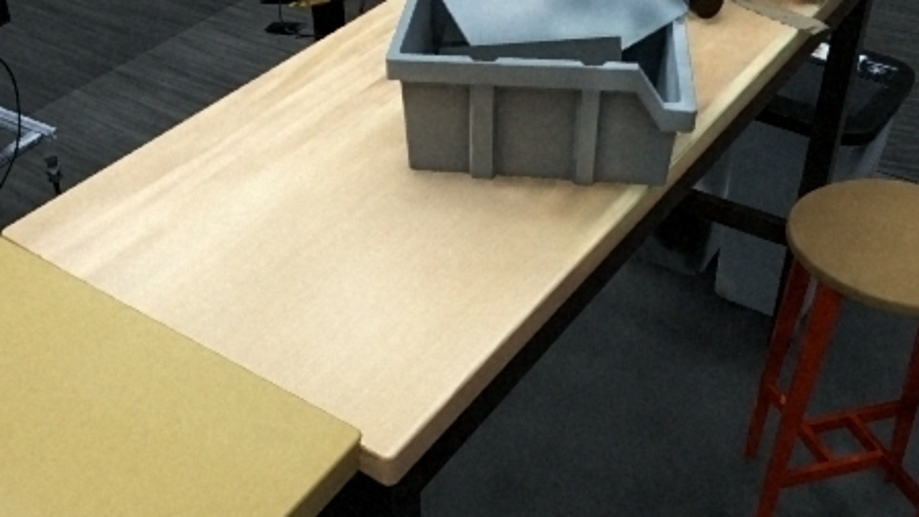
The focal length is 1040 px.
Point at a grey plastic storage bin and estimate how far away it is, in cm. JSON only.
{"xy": [587, 128], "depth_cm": 120.3}
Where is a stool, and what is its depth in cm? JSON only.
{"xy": [835, 224], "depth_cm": 166.9}
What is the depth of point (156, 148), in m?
1.41
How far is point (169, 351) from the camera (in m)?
1.06
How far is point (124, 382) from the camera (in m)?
1.03
